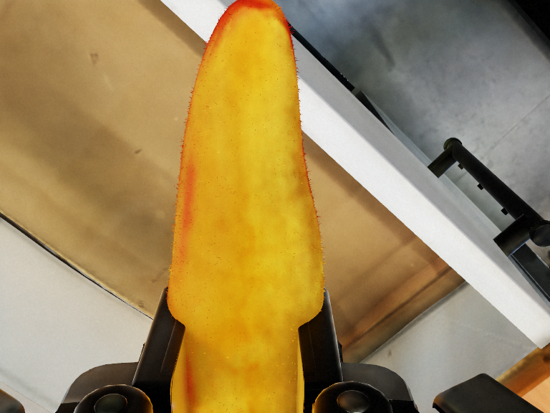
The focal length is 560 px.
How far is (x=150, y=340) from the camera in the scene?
4.13 inches

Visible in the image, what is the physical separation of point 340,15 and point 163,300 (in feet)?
2.08

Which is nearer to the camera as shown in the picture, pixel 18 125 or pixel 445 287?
pixel 18 125

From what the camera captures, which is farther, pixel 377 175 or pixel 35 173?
pixel 35 173

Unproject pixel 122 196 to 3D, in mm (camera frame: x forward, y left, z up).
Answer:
(272, 75, 5)

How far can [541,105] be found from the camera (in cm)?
73.8

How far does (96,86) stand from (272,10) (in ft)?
0.56

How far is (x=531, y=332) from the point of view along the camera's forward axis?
21.0 cm

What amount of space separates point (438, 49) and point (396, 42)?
2.17 inches

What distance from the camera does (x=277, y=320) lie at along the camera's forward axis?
106 mm

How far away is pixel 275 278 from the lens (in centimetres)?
10.5

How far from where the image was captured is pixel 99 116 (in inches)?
9.97

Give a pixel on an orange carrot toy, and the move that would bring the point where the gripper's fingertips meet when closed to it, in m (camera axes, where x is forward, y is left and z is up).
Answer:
(240, 230), offset (-0.029, 0.000, 0.022)

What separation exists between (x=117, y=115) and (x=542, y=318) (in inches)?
7.69

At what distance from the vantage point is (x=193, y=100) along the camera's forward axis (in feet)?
0.34

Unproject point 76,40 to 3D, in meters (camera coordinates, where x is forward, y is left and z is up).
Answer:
(0.239, 0.085, 0.071)

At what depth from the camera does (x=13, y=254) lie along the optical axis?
26.8 centimetres
